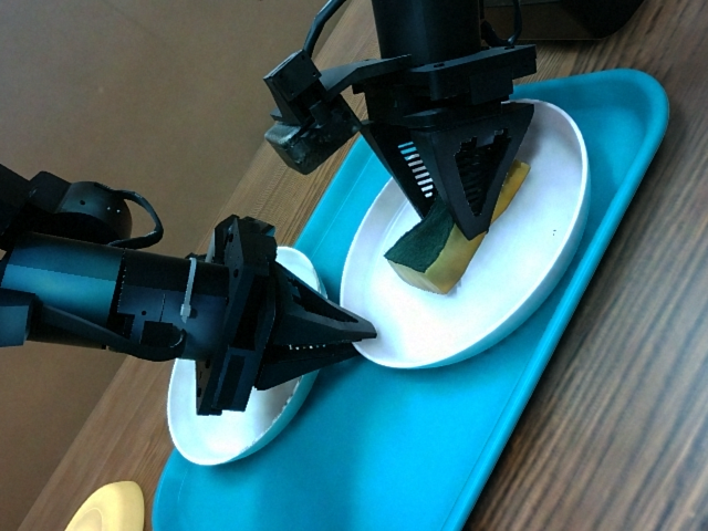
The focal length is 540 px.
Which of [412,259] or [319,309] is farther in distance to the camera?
[319,309]

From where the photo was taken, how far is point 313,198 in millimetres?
571

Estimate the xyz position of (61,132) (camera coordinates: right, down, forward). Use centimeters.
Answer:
(-38.3, -17.4, 71.2)

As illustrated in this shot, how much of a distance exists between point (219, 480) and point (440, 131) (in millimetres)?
317

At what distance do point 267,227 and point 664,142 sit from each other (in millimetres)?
247

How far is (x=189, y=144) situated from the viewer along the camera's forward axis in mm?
786

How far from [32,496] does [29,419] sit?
13.4 cm

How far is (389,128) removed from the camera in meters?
0.33

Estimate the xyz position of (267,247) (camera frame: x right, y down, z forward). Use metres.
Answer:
(-0.048, -0.010, 0.303)

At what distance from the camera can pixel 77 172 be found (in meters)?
0.73

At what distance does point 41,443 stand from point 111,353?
0.17m

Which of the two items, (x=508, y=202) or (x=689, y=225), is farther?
(x=508, y=202)

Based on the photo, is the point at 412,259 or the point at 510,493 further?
the point at 412,259

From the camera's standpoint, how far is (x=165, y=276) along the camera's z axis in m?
0.28

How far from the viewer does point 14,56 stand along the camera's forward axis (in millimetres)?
672

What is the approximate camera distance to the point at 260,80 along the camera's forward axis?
811 millimetres

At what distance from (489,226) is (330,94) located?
0.12 metres

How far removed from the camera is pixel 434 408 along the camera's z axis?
0.963 ft

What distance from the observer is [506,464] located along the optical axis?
24.9cm

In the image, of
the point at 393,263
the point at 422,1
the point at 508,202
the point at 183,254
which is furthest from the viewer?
the point at 183,254

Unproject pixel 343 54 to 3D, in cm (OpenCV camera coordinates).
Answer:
(-1.4, -28.7, 74.1)

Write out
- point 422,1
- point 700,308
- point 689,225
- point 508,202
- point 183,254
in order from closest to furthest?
point 700,308
point 689,225
point 422,1
point 508,202
point 183,254

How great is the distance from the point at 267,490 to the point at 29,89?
23.73 inches
